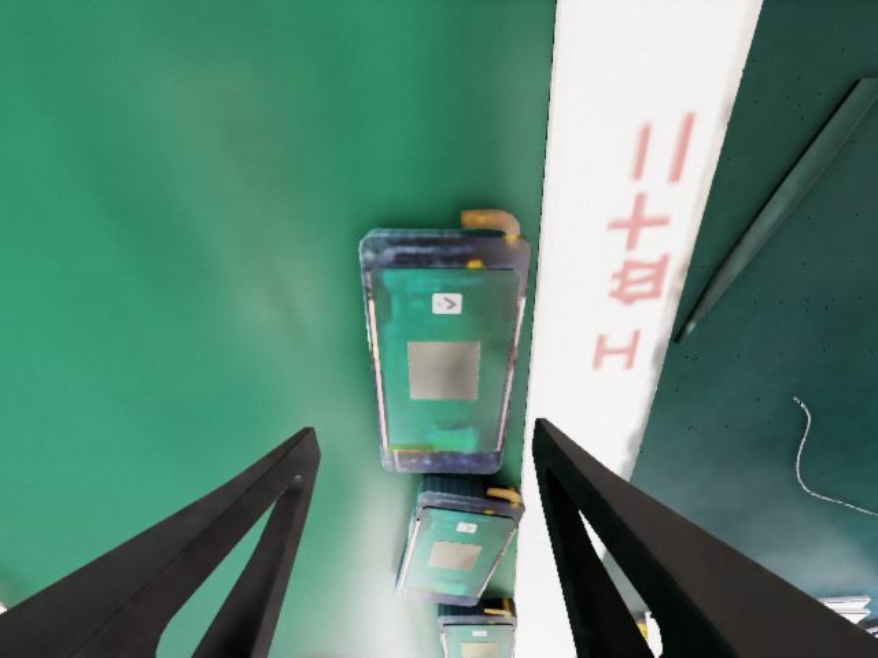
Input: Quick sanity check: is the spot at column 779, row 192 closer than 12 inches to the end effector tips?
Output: Yes
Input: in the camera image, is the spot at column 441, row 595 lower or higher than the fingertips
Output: Lower
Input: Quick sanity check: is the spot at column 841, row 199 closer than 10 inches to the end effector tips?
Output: Yes
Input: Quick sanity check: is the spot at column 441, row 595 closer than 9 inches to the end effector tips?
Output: Yes
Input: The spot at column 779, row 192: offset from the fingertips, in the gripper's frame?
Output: 4.5 inches right; 2.8 inches up; 1.3 inches forward
